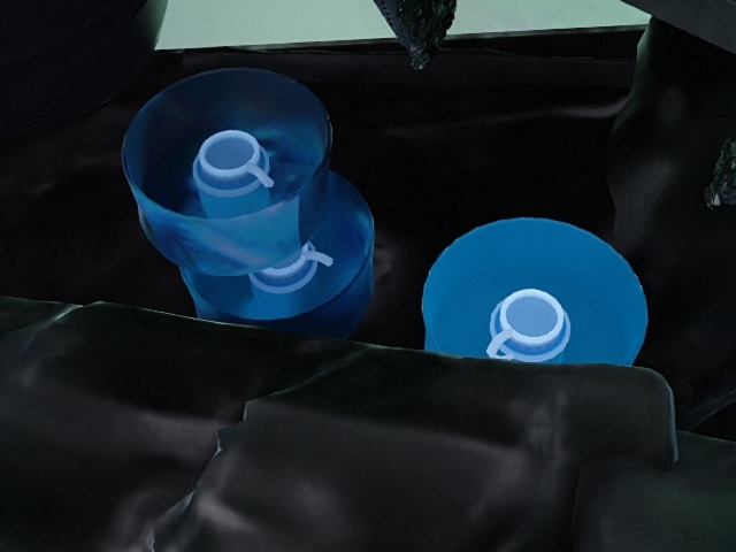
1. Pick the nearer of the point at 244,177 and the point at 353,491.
point at 353,491
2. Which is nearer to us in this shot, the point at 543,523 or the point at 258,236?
point at 543,523
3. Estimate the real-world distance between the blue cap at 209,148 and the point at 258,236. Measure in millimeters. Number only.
33
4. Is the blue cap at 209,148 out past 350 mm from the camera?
No
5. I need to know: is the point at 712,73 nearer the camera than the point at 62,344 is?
No
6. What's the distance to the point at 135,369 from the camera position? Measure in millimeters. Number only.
172
